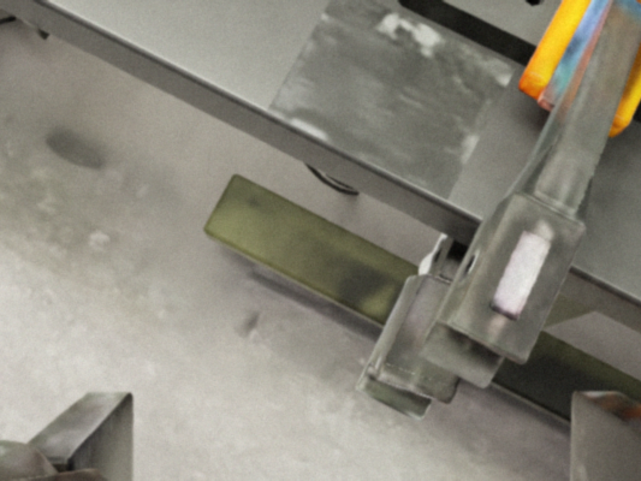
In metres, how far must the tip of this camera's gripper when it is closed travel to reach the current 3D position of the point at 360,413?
0.89

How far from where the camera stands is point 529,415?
3.380 ft

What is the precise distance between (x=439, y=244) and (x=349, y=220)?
0.76 m

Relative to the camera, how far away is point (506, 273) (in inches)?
7.39

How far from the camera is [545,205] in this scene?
0.19m

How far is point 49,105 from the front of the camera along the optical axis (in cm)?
107.7

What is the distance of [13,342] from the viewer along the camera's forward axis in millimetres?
1019

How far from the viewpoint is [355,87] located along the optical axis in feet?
0.80

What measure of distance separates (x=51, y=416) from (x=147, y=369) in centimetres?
11.6

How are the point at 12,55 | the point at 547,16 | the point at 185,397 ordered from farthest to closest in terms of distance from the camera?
the point at 12,55, the point at 185,397, the point at 547,16

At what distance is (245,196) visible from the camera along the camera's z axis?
3.156 ft

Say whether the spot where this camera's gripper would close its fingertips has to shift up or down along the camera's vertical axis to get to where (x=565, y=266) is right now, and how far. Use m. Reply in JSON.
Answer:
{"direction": "up", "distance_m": 0.027}

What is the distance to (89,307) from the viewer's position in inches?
40.59

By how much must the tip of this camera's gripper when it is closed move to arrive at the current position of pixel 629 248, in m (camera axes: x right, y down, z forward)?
(0.075, -0.030, 0.097)

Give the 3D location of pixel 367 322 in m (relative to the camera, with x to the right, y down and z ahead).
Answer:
(0.053, 0.093, 1.042)

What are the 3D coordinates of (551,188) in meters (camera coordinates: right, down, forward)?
(0.048, -0.011, 0.192)

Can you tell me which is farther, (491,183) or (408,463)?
(408,463)

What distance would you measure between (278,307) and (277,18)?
2.644 ft

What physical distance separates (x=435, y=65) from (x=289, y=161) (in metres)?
0.83

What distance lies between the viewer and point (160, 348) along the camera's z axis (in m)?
1.02

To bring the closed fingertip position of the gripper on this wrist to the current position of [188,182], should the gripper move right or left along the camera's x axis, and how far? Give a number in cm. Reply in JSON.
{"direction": "left", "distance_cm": 15.8}

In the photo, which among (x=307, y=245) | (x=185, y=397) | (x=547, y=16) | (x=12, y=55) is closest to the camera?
(x=547, y=16)

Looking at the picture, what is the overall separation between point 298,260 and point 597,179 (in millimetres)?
715

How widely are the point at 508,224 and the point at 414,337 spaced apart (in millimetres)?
92

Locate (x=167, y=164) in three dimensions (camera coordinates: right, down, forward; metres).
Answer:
(-0.178, -0.089, 1.069)

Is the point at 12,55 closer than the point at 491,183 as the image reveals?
No
